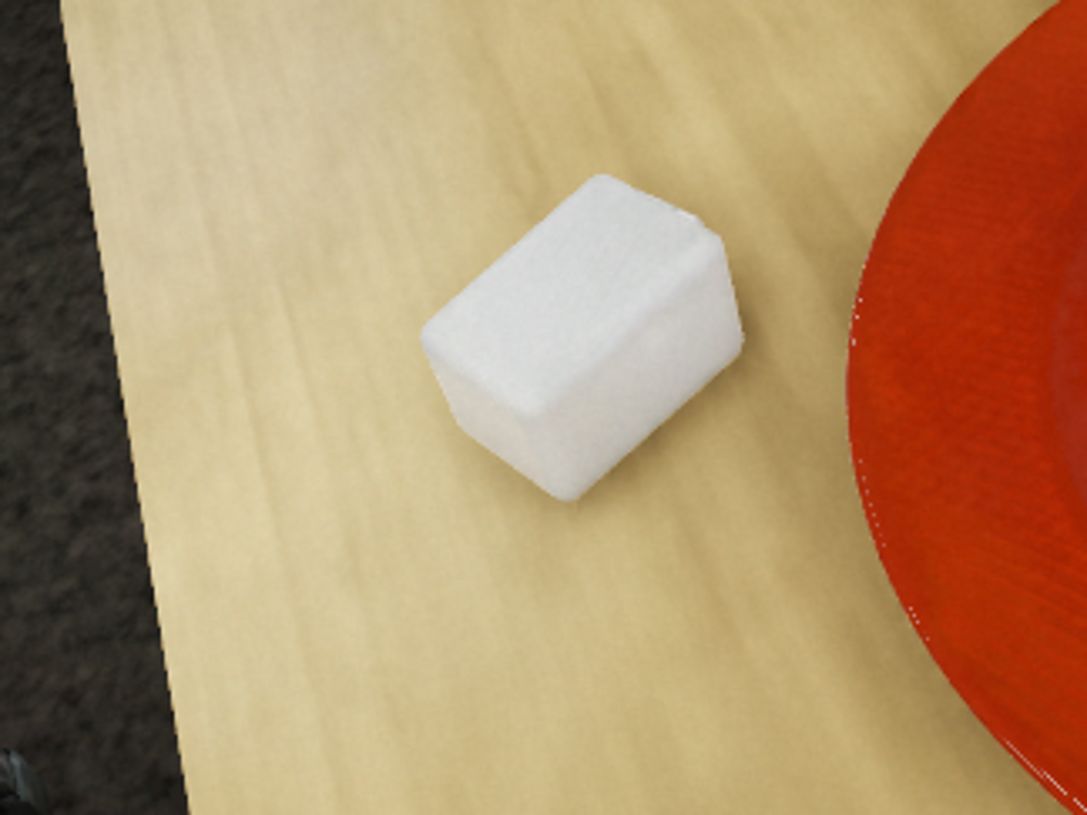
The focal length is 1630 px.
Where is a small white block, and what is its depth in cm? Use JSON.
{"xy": [612, 373], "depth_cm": 31.2}
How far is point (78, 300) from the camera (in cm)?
166.0
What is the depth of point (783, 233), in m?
0.35
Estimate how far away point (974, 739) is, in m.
0.28
